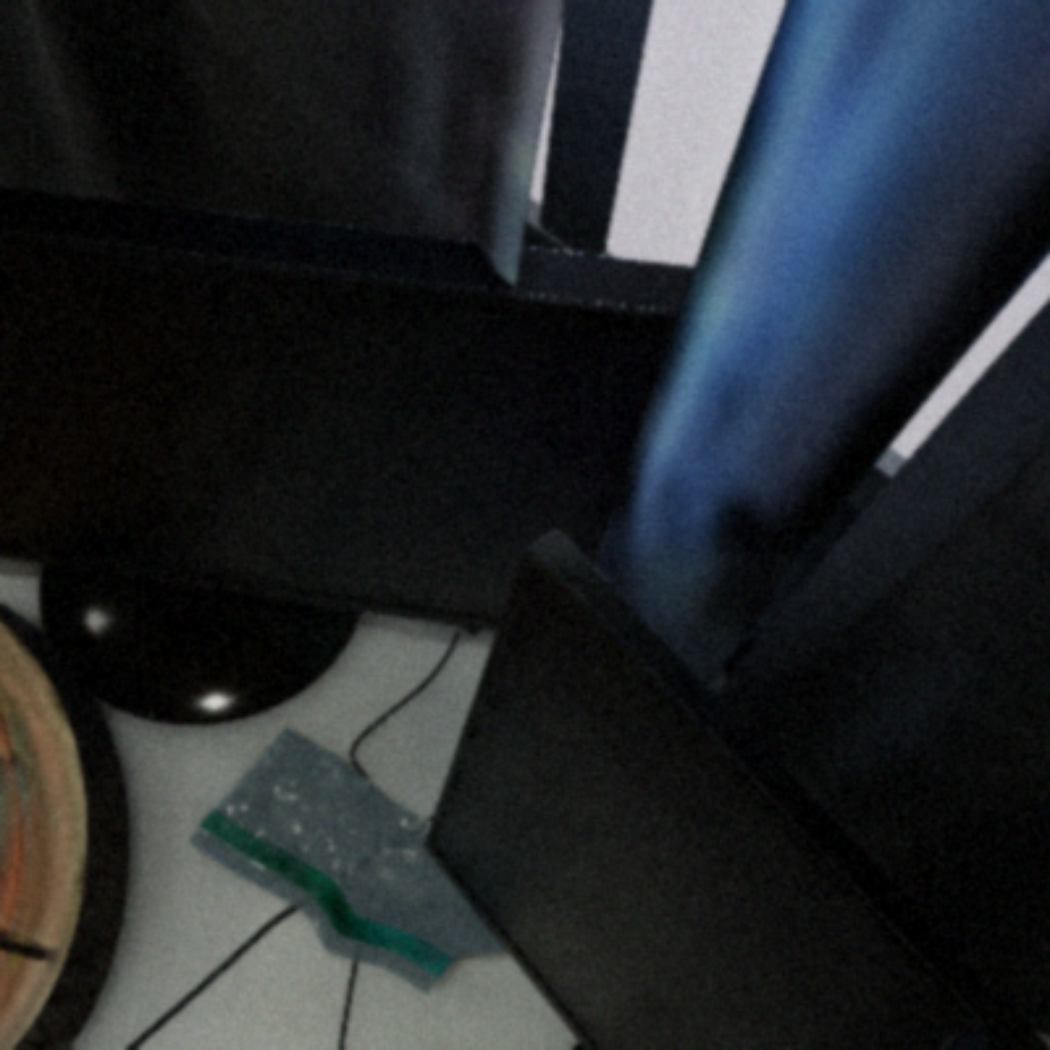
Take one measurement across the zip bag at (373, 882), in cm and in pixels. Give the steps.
True size ≈ 17.4 cm
Edge pixels: (241, 778), (469, 957)
Size in the image = sqrt((469 - 241)^2 + (957 - 778)^2) = 290 px
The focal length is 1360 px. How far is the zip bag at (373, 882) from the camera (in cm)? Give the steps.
Depth = focal length * true size / size in the image = 1360 * 17.4 / 290 = 81.6 cm
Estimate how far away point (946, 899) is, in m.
0.656
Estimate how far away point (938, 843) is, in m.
0.637
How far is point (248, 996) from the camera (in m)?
0.789
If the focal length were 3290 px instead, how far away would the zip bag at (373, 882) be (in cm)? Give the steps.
Depth = focal length * true size / size in the image = 3290 * 17.4 / 290 = 197.4 cm
